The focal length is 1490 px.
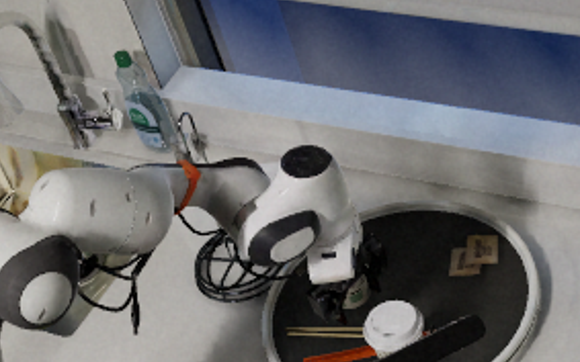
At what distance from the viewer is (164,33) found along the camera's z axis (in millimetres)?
2827

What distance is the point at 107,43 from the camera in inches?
111.53

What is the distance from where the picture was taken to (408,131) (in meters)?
2.567

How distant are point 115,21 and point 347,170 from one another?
0.514 m

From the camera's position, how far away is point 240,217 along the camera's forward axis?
6.739 feet

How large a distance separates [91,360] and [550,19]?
0.946 metres

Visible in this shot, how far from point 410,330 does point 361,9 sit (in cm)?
61.5

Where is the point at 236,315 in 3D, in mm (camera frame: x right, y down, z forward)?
(-89, 227, 2496)

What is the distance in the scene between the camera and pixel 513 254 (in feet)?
7.885

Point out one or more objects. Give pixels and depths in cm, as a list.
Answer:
- dish soap bottle (138, 103): 278.9 cm

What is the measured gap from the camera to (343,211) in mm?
2088

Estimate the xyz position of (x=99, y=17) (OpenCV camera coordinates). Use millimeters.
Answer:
(-355, -305, 2787)

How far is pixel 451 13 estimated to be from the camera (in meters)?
2.414

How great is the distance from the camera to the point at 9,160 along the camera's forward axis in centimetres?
314.1
